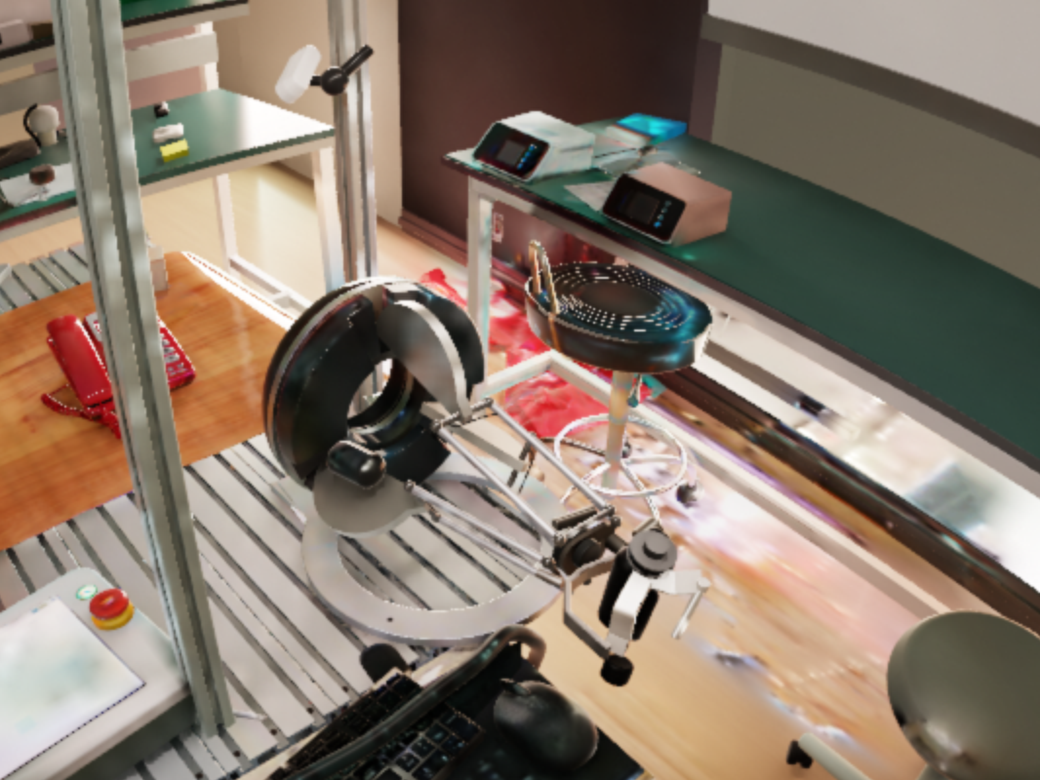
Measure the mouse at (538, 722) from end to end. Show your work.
Actual span ≈ 9.7 cm
Edges: (495, 701), (594, 750)
Span in pixels = √((594 − 495)² + (750 − 701)²) = 110 px
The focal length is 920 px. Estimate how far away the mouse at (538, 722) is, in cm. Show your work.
Distance = focal length × actual span ÷ span in pixels = 920 × 9.7 ÷ 110 = 81.1 cm
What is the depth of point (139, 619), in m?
0.829
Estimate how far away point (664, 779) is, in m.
1.589
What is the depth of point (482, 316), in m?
2.156
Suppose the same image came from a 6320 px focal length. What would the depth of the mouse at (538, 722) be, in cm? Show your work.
Distance = focal length × actual span ÷ span in pixels = 6320 × 9.7 ÷ 110 = 557.3 cm
